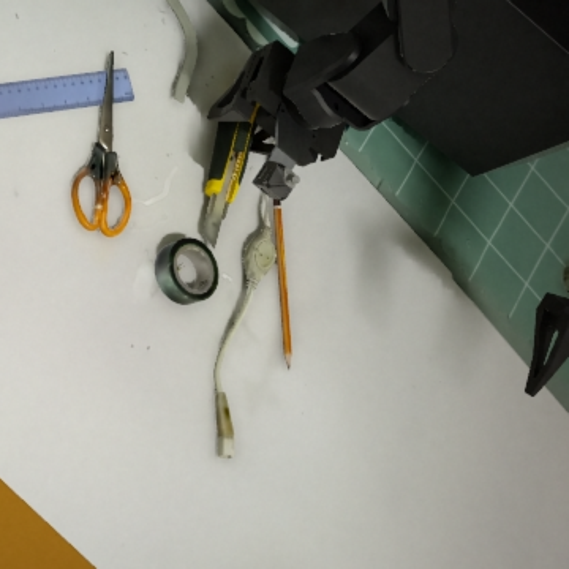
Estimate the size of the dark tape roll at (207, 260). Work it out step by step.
Physical size ≈ 5.5 cm
Edges: (176, 242), (196, 301)
Size in pixels = √((196 − 176)² + (301 − 242)²) = 62 px
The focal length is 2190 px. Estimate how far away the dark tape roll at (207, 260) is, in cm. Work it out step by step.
Depth = focal length × physical size / size in pixels = 2190 × 5.5 / 62 = 194.3 cm
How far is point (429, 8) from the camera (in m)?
1.796
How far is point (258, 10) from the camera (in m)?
2.087
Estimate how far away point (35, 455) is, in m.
1.805
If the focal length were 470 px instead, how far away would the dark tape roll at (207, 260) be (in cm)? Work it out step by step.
Depth = focal length × physical size / size in pixels = 470 × 5.5 / 62 = 41.7 cm
